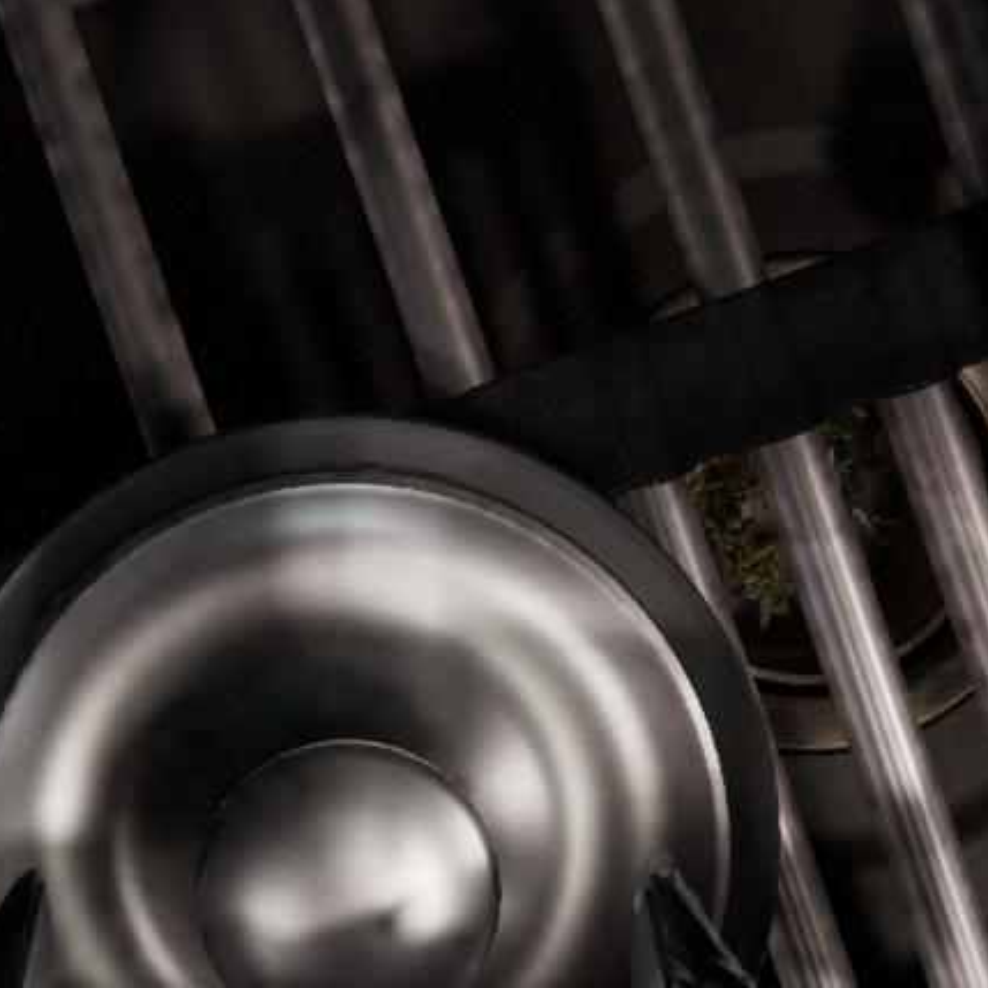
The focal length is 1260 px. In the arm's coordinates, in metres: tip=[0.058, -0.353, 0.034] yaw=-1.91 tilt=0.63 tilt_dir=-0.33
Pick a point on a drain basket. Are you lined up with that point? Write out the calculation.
Drain basket: pixel (756, 325)
Where the gripper would land, going straight down: (344, 902)
Error right in the picture ≈ 0.046 m
Error up in the picture ≈ 0.054 m
Picture right, in the arm's axes = (cos(yaw), sin(yaw)) = (cos(-1.91), sin(-1.91)) = (-0.333, -0.943)
Picture up, in the arm's axes = (-sin(yaw), cos(yaw)) = (0.943, -0.333)
Move = error right × picture right + error up × picture up = 0.046 × (-0.333, -0.943) + 0.054 × (0.943, -0.333) = (0.036, -0.061) m
Goal = tip + move = (0.058, -0.353) + (0.036, -0.061) = (0.094, -0.414) m
Distance to move = √(0.036² + (-0.061)²) = 0.071 m
Lined up (within 0.02 m)? 0.071 ≥ 0.02, so no
